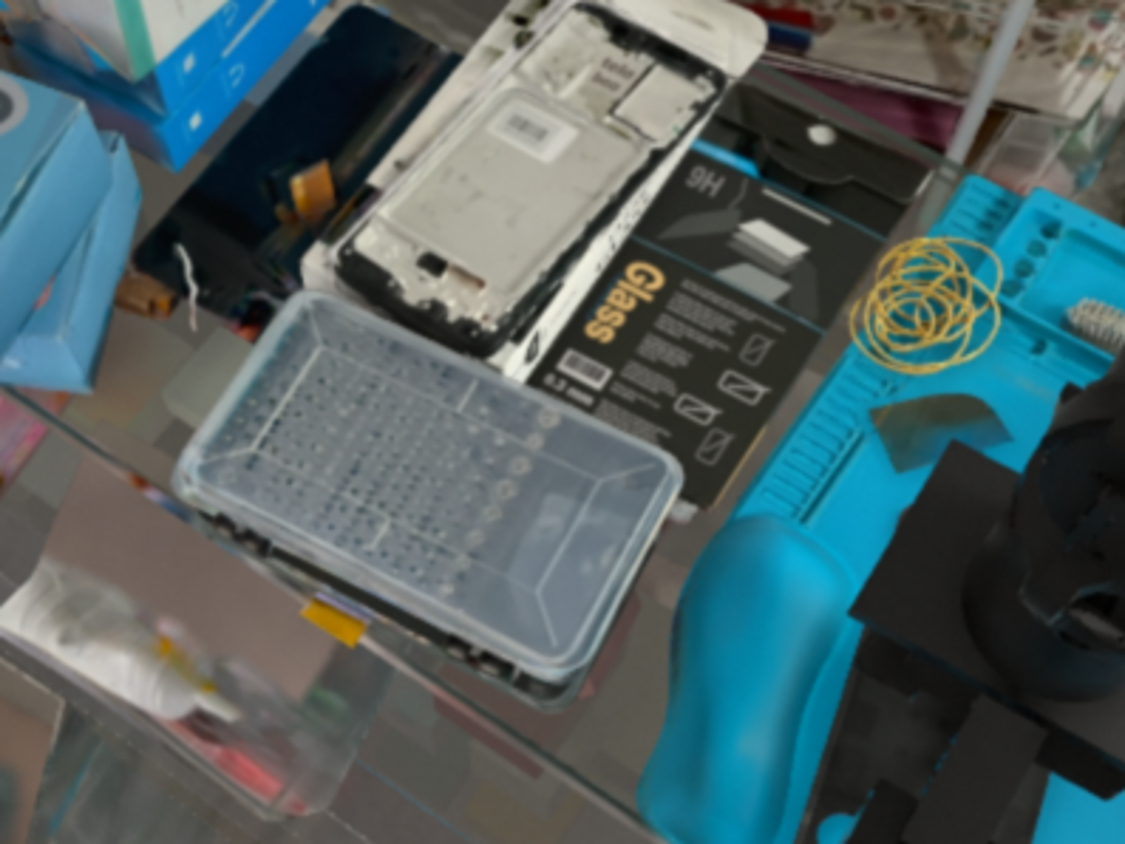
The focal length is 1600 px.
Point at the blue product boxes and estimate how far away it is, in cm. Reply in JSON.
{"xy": [262, 52], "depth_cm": 70.1}
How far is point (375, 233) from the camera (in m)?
0.62
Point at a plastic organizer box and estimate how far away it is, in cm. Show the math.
Location: (449, 488)
Edge pixels: (212, 408), (625, 604)
Apparent size = √((625 − 212)² + (604 − 408)²) = 457 px
Real size ≈ 16.6 cm
Depth = focal length × real size ÷ apparent size = 1600 × 16.6 ÷ 457 = 58.1 cm
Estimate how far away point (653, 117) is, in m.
0.64
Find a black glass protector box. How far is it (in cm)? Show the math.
Location: (772, 244)
Edge pixels: (634, 220), (821, 342)
Apparent size = √((821 − 634)² + (342 − 220)²) = 223 px
Real size ≈ 9.2 cm
Depth = focal length × real size ÷ apparent size = 1600 × 9.2 ÷ 223 = 66.0 cm
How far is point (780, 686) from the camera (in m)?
0.57
